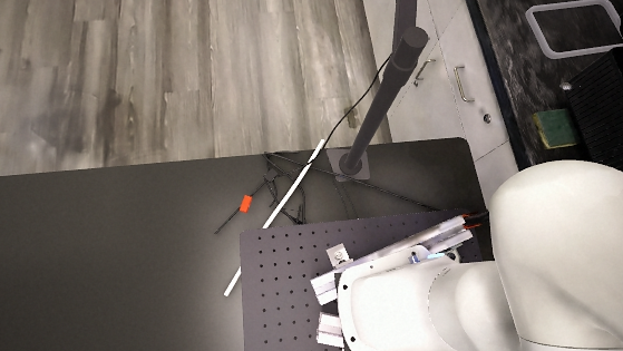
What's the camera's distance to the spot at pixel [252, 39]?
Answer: 1.772 meters
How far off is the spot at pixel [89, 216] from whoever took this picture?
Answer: 0.637 meters
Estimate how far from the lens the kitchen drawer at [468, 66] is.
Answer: 0.883 meters
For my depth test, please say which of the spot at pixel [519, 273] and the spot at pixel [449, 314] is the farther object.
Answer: the spot at pixel [449, 314]
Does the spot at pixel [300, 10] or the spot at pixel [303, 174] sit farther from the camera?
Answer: the spot at pixel [300, 10]
